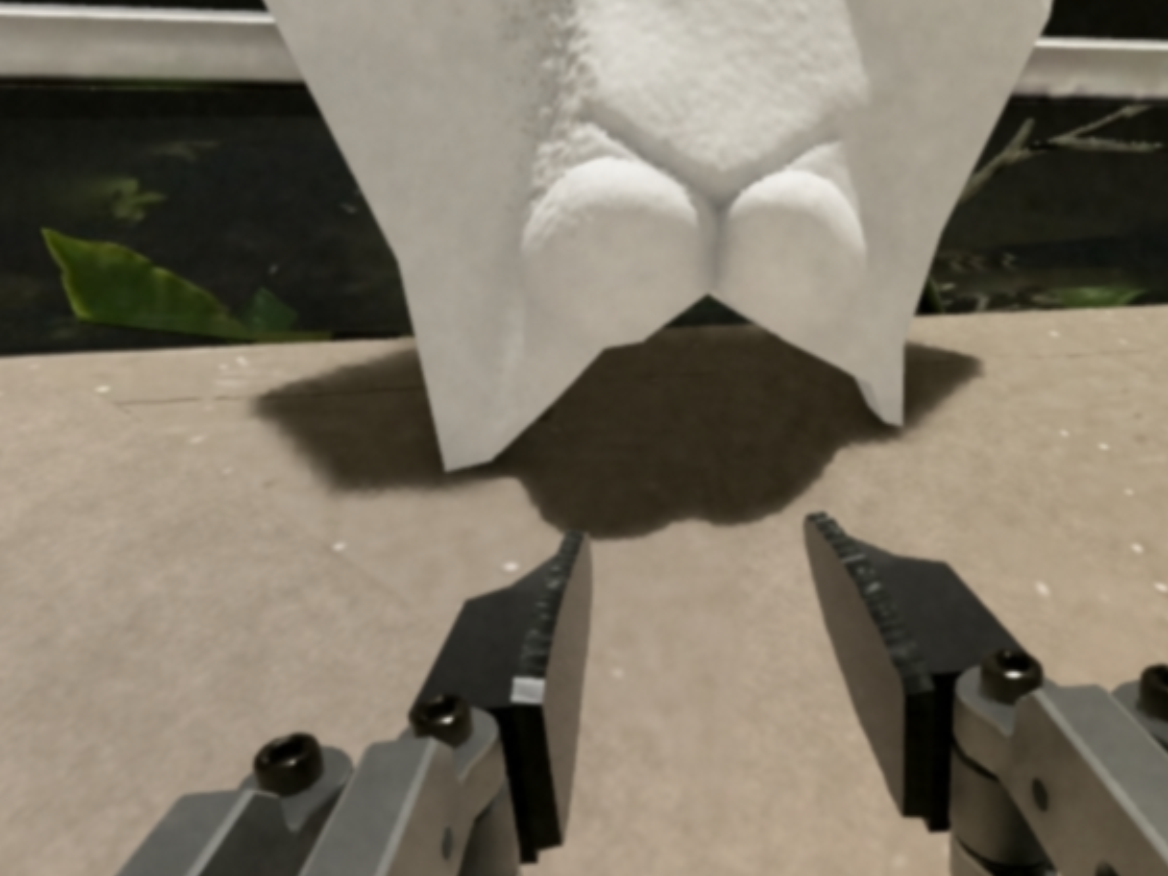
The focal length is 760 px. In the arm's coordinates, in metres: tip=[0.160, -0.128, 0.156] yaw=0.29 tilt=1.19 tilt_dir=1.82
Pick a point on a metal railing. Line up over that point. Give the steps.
Metal railing: at (9, 49)
Where the gripper would land: (677, 788)
Gap right in the picture ≈ -0.246 m
Gap up in the picture ≈ 0.235 m
Picture right, in the arm's axes = (cos(yaw), sin(yaw)) = (cos(0.29), sin(0.29)) = (0.958, 0.286)
Picture up, in the arm's axes = (-sin(yaw), cos(yaw)) = (-0.286, 0.958)
Move = gap right · picture right + gap up · picture up = -0.246 · (0.958, 0.286) + 0.235 · (-0.286, 0.958) = (-0.303, 0.155) m
Target = tip + move = (0.160, -0.128) + (-0.303, 0.155) = (-0.143, 0.027) m
Length of the move = √((-0.303)² + 0.155²) = 0.340 m
Already lined up (within 0.02 m)? 0.340 ≥ 0.02, so no
